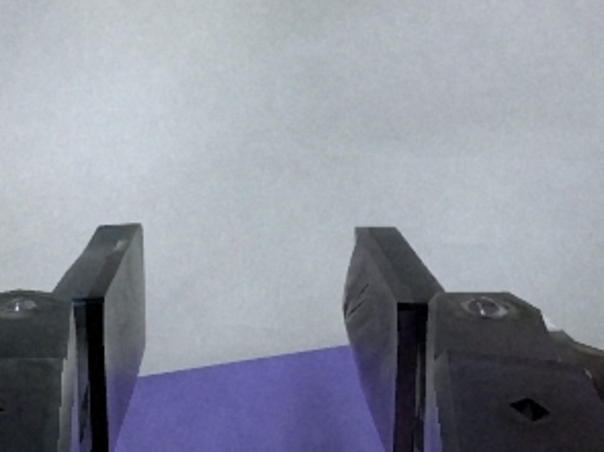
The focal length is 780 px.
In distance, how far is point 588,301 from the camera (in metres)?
0.234

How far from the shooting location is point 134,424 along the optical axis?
223mm

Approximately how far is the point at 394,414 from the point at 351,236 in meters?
0.148

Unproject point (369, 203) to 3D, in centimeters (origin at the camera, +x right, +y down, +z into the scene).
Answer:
(2.1, -0.7, 24.6)

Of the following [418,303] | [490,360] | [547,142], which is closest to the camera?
[490,360]

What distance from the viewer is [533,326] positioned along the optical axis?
3.17 inches

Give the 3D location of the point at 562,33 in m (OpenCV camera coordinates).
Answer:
(0.087, -0.065, 0.265)

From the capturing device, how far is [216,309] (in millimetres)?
235

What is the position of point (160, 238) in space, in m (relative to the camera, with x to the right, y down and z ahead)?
(-0.044, 0.004, 0.243)

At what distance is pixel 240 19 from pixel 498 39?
0.291 feet

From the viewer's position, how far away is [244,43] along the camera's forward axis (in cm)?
26.7

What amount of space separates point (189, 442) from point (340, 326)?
0.178 ft

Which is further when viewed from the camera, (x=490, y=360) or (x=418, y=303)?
(x=418, y=303)

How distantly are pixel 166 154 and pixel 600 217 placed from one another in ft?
0.446

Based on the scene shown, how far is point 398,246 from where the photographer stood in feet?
0.378

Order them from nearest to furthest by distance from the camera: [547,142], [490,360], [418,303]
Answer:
[490,360], [418,303], [547,142]

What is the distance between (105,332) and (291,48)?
0.189m

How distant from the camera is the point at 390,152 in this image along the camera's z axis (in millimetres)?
251

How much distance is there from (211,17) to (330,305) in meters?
0.112

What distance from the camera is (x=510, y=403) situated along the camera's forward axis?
5.6 centimetres

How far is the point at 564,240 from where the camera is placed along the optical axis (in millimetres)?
240

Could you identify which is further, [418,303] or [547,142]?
[547,142]
